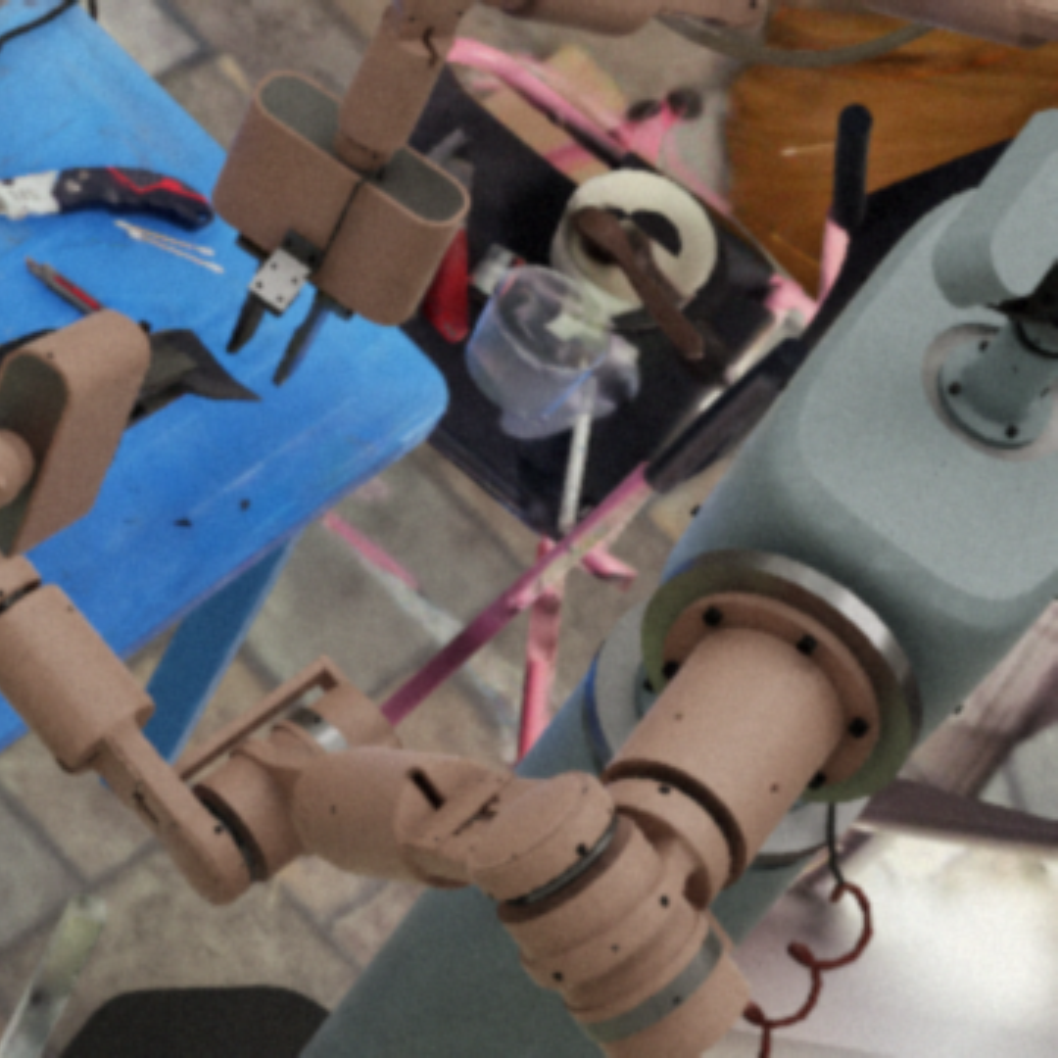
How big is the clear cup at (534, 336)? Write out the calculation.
Actual size ≈ 10.3 cm
Opposite edges: (480, 390), (583, 288)
Size in the image = √((583 − 480)² + (390 − 288)²) = 145 px
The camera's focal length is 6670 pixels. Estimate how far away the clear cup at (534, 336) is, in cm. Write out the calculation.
Distance = focal length × actual size / size in the image = 6670 × 10.3 / 145 = 473.8 cm
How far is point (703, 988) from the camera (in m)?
3.536
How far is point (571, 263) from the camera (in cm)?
479.8
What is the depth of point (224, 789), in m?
3.829
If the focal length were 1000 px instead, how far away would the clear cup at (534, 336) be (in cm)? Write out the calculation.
Distance = focal length × actual size / size in the image = 1000 × 10.3 / 145 = 71.0 cm
